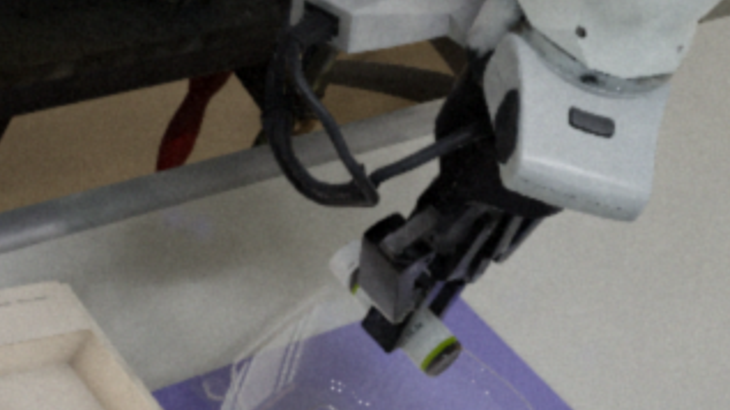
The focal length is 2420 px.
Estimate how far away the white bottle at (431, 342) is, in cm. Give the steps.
Real size: about 2.3 cm
Endpoints: (413, 361), (446, 328)
Size in the image = sqrt((446 - 413)^2 + (361 - 328)^2) = 47 px
Depth = focal length * real size / size in the image = 2420 * 2.3 / 47 = 118.4 cm
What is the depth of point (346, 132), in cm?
156.1
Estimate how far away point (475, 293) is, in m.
1.49
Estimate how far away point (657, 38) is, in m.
1.03
